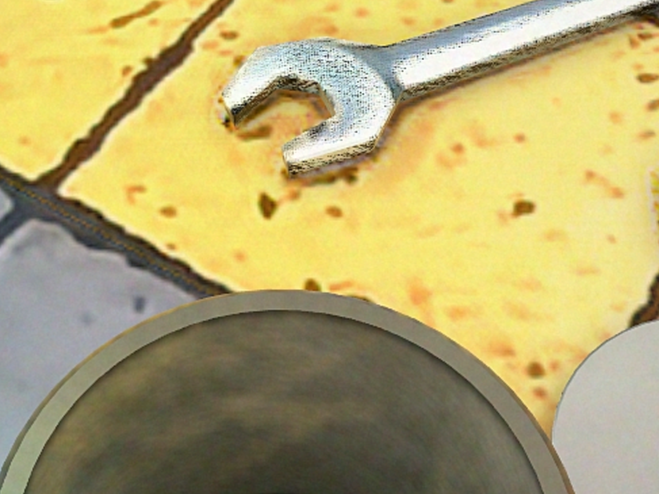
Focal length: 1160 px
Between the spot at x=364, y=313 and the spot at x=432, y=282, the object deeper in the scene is the spot at x=432, y=282.
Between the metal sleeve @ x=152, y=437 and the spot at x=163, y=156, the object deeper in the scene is the spot at x=163, y=156.
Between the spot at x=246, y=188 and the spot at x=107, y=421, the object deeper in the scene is the spot at x=246, y=188.
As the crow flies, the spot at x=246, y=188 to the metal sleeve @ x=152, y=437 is 0.157 meters.
